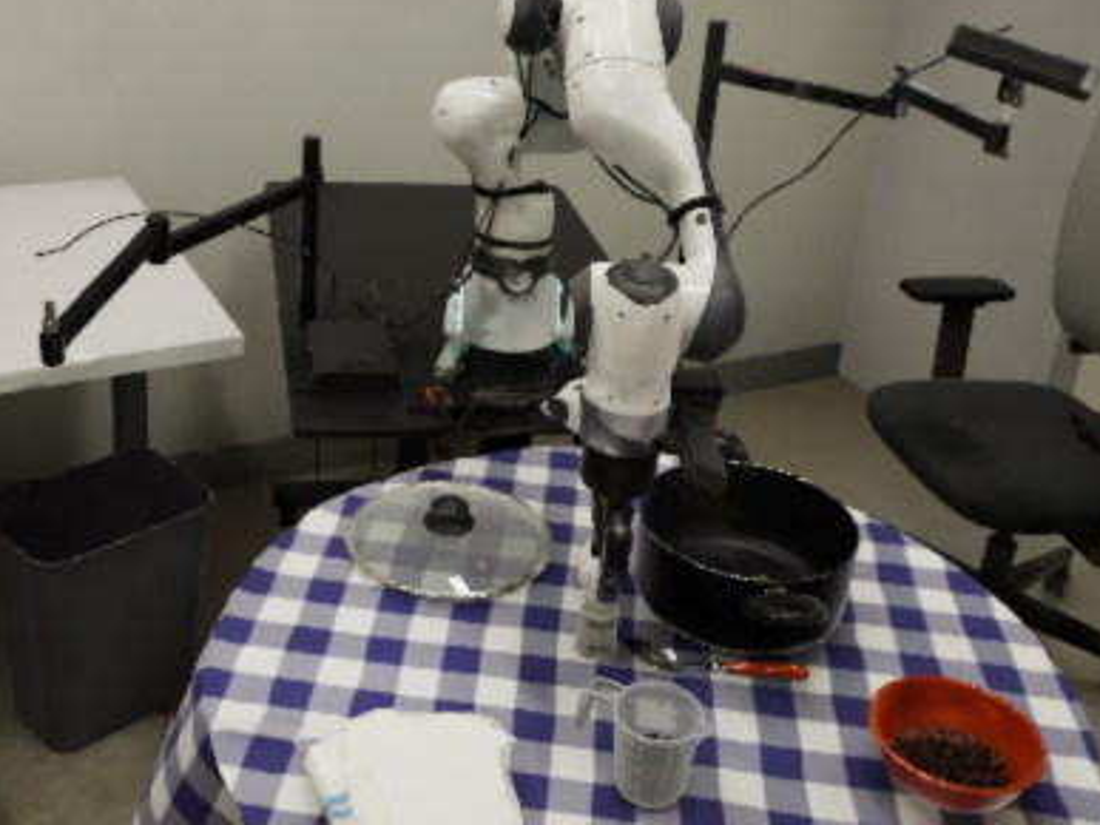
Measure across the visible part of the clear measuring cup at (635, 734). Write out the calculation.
Physical size ≈ 9.8 cm
Opposite edges: (614, 782), (659, 683)
Apparent size = √((659 − 614)² + (782 − 683)²) = 109 px
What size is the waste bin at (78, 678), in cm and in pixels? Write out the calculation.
Physical size ≈ 44.4 cm
Opposite edges: (87, 464), (135, 722)
Apparent size = √((135 − 87)² + (722 − 464)²) = 262 px
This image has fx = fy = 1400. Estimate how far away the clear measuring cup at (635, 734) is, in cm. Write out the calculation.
Depth = focal length × physical size ÷ apparent size = 1400 × 9.8 ÷ 109 = 125.9 cm
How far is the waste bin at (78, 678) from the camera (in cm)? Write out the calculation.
Depth = focal length × physical size ÷ apparent size = 1400 × 44.4 ÷ 262 = 237.3 cm
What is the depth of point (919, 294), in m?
2.703
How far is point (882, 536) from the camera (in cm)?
173.8
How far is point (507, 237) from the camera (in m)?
1.965
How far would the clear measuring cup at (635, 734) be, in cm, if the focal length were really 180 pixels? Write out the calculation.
Depth = focal length × physical size ÷ apparent size = 180 × 9.8 ÷ 109 = 16.2 cm
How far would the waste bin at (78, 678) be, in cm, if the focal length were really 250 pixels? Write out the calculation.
Depth = focal length × physical size ÷ apparent size = 250 × 44.4 ÷ 262 = 42.4 cm
